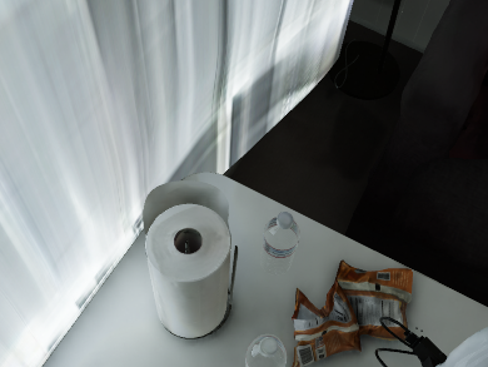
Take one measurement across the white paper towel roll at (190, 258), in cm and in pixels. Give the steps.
Actual size ≈ 11.6 cm
Edge pixels: (147, 262), (229, 255)
Size in pixels = √((229 − 147)² + (262 − 255)²) = 82 px
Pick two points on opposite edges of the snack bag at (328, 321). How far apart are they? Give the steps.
Actual size ≈ 11.5 cm
Edge pixels: (295, 329), (355, 315)
Size in pixels = √((355 − 295)² + (329 − 315)²) = 62 px
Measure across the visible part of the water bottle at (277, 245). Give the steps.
Actual size ≈ 5.9 cm
Edge pixels: (262, 243), (296, 248)
Size in pixels = √((296 − 262)² + (248 − 243)²) = 34 px
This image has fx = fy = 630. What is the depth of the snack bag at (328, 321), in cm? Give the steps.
Distance from the camera = focal length × actual size ÷ size in pixels = 630 × 11.5 ÷ 62 = 116.9 cm
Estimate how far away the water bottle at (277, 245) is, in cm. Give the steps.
Distance from the camera = focal length × actual size ÷ size in pixels = 630 × 5.9 ÷ 34 = 109.3 cm
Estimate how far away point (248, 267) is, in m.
1.22
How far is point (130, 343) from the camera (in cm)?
111.1
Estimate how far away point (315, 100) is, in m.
2.39
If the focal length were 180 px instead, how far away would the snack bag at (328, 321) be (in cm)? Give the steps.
Distance from the camera = focal length × actual size ÷ size in pixels = 180 × 11.5 ÷ 62 = 33.4 cm
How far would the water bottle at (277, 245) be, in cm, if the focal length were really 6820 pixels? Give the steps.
Distance from the camera = focal length × actual size ÷ size in pixels = 6820 × 5.9 ÷ 34 = 1183.5 cm
